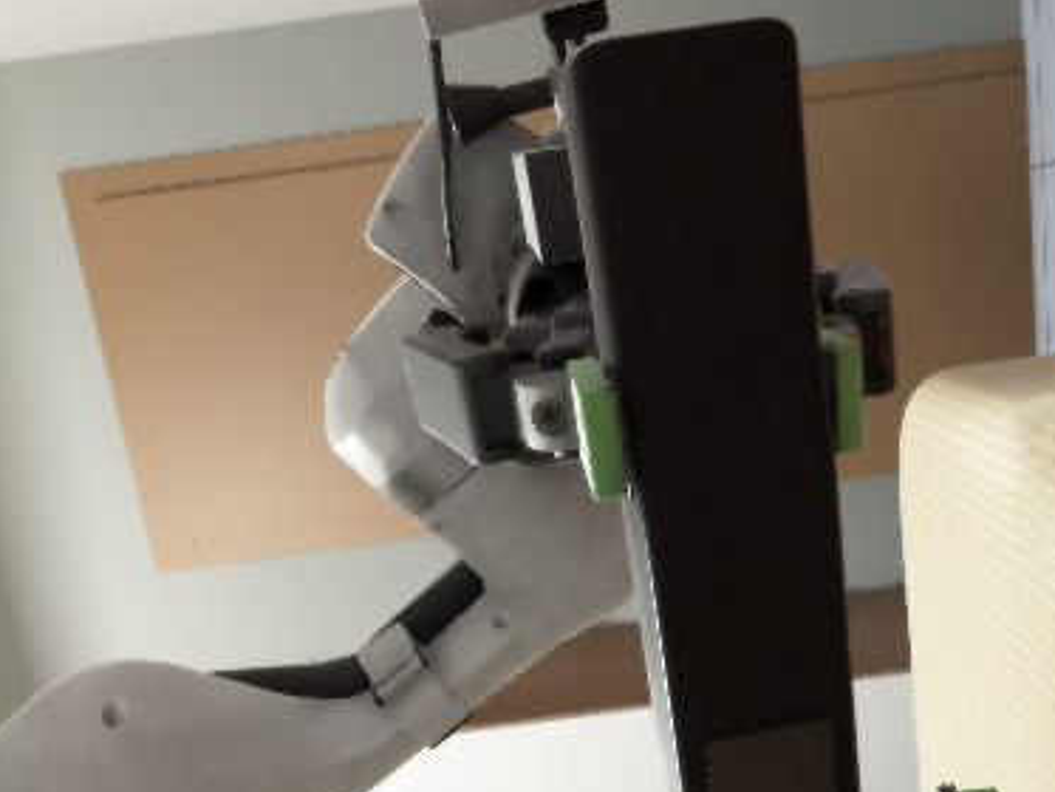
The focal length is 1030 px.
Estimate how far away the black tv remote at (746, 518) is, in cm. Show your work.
Physical size ≈ 4.5 cm
Opposite edges: (628, 535), (839, 505)
Apparent size = sqrt((839 - 628)^2 + (535 - 505)^2) = 213 px
Distance from the camera = focal length * physical size / apparent size = 1030 * 4.5 / 213 = 21.8 cm
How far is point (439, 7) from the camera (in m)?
0.30
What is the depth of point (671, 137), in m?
0.19
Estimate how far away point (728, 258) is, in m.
0.20
